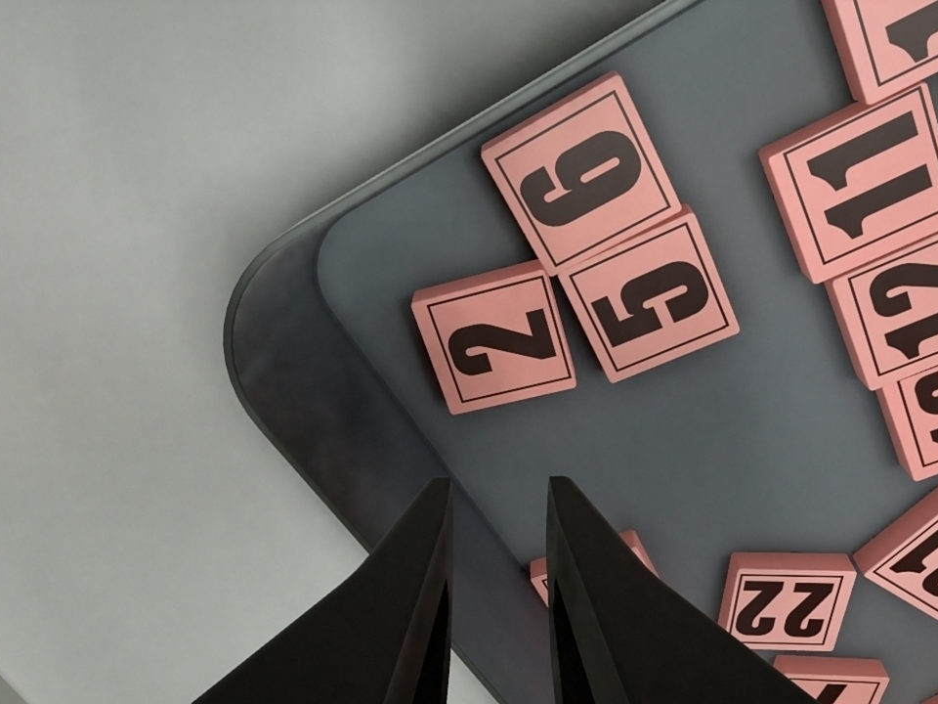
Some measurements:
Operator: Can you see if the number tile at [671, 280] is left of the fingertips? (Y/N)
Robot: N
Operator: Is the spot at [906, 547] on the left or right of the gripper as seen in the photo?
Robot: Right
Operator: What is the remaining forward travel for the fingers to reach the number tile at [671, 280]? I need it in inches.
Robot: 2 in
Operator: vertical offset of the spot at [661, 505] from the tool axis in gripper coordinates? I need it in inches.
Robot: Down: 2 in
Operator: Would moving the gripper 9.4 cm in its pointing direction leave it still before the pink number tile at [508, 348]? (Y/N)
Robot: N
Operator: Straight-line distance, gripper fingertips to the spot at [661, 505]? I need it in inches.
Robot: 4 in
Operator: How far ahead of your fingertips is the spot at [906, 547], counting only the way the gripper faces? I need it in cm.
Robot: 6 cm
